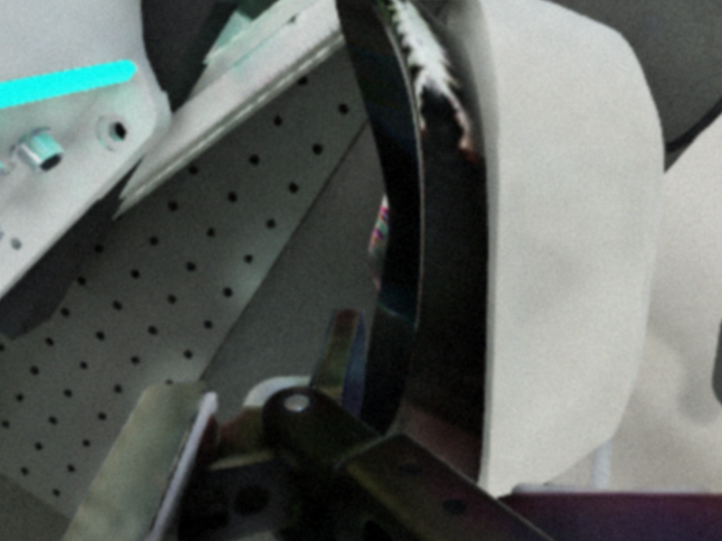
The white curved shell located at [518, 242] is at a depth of 16.5cm.
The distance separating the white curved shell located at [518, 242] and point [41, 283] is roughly 25.1cm.
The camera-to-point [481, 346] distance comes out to 18.8cm.
